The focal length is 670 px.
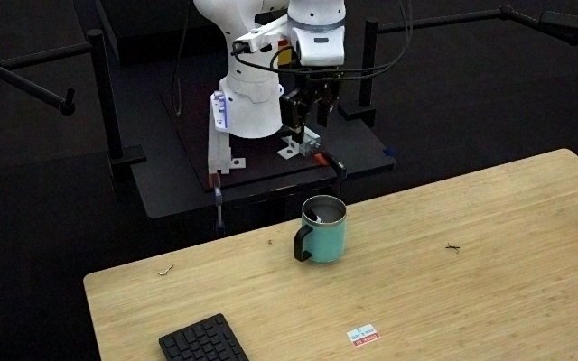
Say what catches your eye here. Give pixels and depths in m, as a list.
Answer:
- teal mug (316, 238): 1.333 m

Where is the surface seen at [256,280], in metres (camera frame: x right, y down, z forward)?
(-0.066, 0.200, 1.341)

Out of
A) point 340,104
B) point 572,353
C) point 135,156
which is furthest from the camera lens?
point 340,104

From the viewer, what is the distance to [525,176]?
5.321ft

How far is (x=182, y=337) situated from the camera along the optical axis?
47.20 inches

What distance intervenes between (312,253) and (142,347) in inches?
14.95

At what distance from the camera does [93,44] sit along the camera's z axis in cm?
138.0

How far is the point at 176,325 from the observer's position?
1.248m

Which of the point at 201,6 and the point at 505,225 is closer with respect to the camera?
the point at 201,6

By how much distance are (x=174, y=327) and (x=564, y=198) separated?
3.080 ft

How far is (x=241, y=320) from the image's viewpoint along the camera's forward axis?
1258mm

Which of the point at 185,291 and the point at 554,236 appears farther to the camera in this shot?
the point at 554,236

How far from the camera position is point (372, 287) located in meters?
1.328

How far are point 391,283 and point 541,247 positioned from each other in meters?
0.349

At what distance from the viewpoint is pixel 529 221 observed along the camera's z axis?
149.0 centimetres

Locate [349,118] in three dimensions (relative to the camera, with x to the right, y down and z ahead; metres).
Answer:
(0.158, -0.160, 1.736)

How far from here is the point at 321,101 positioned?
1.143m

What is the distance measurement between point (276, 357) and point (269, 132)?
0.560 m
